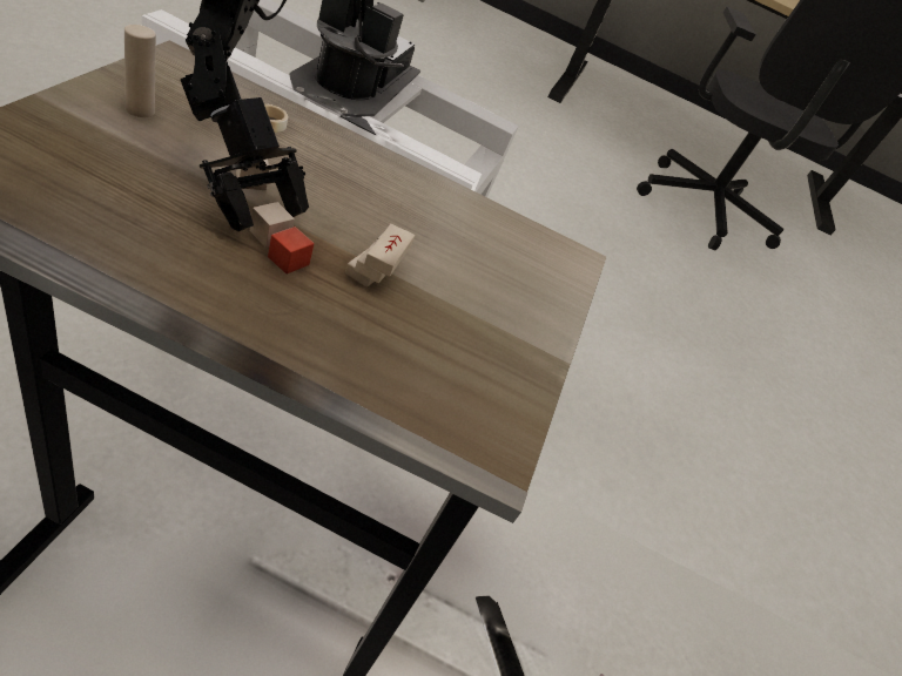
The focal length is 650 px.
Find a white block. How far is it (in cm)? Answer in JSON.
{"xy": [394, 237], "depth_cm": 64.3}
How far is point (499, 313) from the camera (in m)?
0.68
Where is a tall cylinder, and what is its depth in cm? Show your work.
Location: (143, 85)
Opposite edges: (140, 24), (140, 117)
Size in pixels = 117 - 24 = 93 px
Real size: about 9.4 cm
Depth = focal length * real size / size in pixels = 650 * 9.4 / 93 = 65.7 cm
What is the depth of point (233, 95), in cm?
60.6
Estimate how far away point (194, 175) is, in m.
0.68
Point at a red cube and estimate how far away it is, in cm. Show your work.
Location: (290, 243)
Opposite edges: (273, 234), (307, 265)
Size in pixels = sqrt((307 - 273)^2 + (265 - 234)^2) = 46 px
Real size: about 4.4 cm
Depth = focal length * real size / size in pixels = 650 * 4.4 / 46 = 62.2 cm
